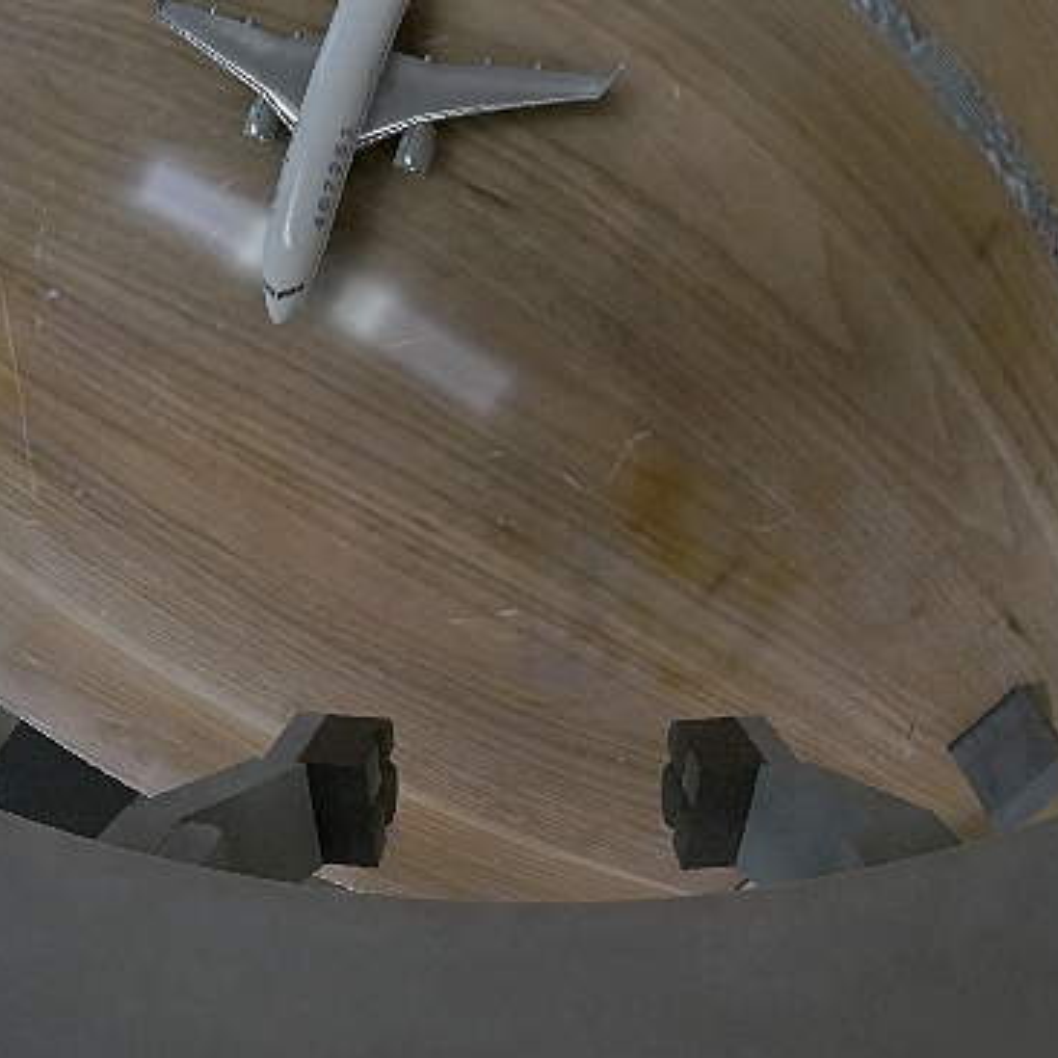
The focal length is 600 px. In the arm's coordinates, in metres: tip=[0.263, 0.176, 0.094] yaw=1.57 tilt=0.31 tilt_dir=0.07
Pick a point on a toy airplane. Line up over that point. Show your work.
Toy airplane: at (383, 91)
Spot straight below the gripper: (518, 484)
Error right in the image ≈ -0.034 m
Error up in the image ≈ 0.116 m
Image right, in the arm's axes = (cos(yaw), sin(yaw)) = (cos(1.57), sin(1.57)) = (0.001, 1.000)
Image up, in the arm's axes = (-sin(yaw), cos(yaw)) = (-1.000, 0.001)
Move = error right · image right + error up · image up = -0.034 · (0.001, 1.000) + 0.116 · (-1.000, 0.001) = (-0.116, -0.034) m
Target = tip + move = (0.263, 0.176) + (-0.116, -0.034) = (0.147, 0.142) m
Length of the move = √((-0.116)² + (-0.034)²) = 0.121 m
Lined up to begin with (within 0.02 m)? 0.121 ≥ 0.02, so no
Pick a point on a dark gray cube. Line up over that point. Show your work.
Dark gray cube: at (992, 750)
Spot straight below the gripper: (518, 484)
Error right in the image ≈ 0.253 m
Error up in the image ≈ -0.130 m
Image right, in the arm's axes = (cos(yaw), sin(yaw)) = (cos(1.57), sin(1.57)) = (0.001, 1.000)
Image up, in the arm's axes = (-sin(yaw), cos(yaw)) = (-1.000, 0.001)
Move = error right · image right + error up · image up = 0.253 · (0.001, 1.000) + (-0.130) · (-1.000, 0.001) = (0.130, 0.253) m
Target = tip + move = (0.263, 0.176) + (0.130, 0.253) = (0.393, 0.429) m
Length of the move = √(0.130² + 0.253²) = 0.284 m
Lined up to begin with (within 0.02 m)? 0.284 ≥ 0.02, so no
